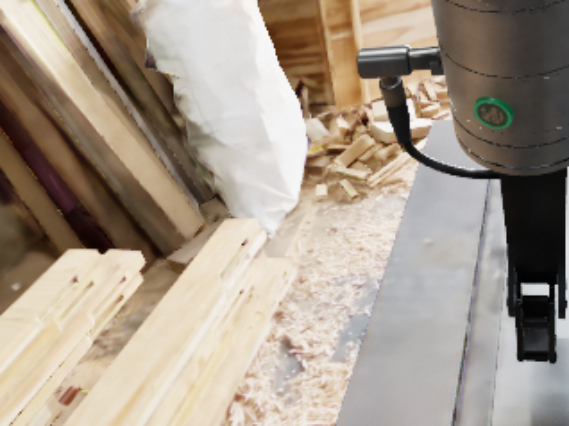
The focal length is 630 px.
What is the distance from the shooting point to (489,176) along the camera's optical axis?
0.859 feet

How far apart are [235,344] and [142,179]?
2.468ft

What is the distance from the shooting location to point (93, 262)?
171.0 centimetres

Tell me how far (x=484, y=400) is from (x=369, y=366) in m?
0.077

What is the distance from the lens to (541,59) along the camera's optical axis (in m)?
0.177

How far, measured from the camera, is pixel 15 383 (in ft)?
4.818

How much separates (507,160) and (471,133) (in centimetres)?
1.6

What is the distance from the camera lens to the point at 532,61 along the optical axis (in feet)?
0.583

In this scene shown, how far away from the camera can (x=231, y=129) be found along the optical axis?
2.274m

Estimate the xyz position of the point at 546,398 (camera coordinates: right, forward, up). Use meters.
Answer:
(0.155, 0.354, -0.110)

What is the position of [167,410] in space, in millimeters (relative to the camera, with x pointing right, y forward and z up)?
(-263, 1459, -454)

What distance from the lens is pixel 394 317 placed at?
0.442m

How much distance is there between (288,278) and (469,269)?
1527 mm

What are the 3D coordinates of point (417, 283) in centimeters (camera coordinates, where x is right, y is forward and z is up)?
(10.2, 46.5, -5.4)

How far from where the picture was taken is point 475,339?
41.6 cm

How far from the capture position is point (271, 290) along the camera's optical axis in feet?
6.168
